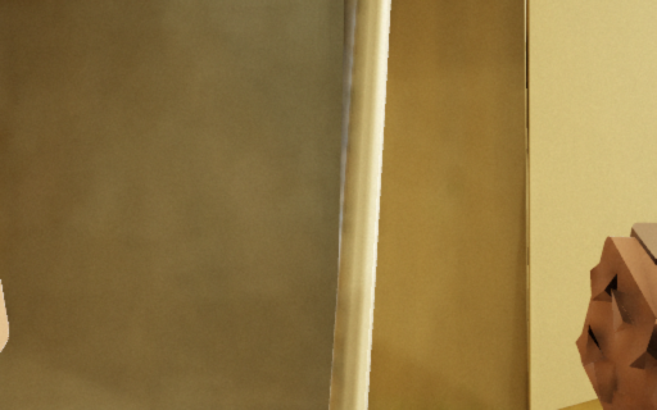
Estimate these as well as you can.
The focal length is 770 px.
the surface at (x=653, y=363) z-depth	5 centimetres
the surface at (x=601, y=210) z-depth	45 centimetres
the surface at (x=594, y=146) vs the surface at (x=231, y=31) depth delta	21 centimetres
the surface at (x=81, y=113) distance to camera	27 centimetres
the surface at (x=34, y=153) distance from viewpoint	28 centimetres
